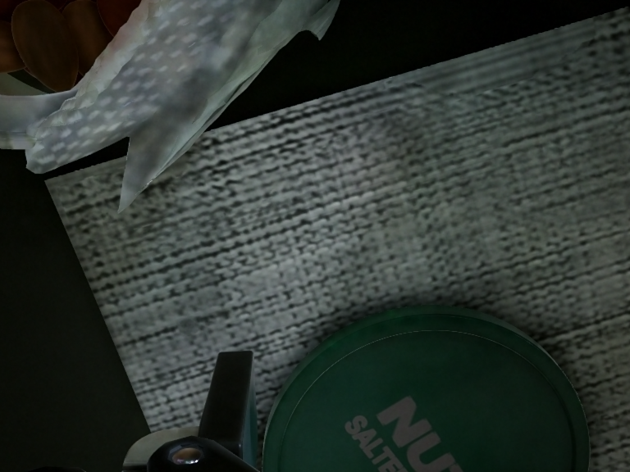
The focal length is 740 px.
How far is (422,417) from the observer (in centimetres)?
18.9

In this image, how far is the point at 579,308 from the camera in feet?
0.62

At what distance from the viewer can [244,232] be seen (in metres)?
0.18

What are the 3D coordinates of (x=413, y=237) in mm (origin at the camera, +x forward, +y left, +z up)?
(183, -24, 0)

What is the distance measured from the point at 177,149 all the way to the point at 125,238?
6.7cm

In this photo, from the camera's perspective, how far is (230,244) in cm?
18.2

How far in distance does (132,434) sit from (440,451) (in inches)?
3.22

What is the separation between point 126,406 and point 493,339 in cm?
9.7

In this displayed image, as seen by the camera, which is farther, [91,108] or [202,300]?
[202,300]

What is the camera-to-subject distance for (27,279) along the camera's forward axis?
0.19 metres

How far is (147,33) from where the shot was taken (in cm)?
10.9

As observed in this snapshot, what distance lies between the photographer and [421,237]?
18.3 centimetres

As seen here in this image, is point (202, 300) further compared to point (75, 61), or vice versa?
point (202, 300)

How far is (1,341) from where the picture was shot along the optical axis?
0.19 metres

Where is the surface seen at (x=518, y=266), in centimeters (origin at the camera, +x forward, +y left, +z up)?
(18.6, -5.1, -0.8)
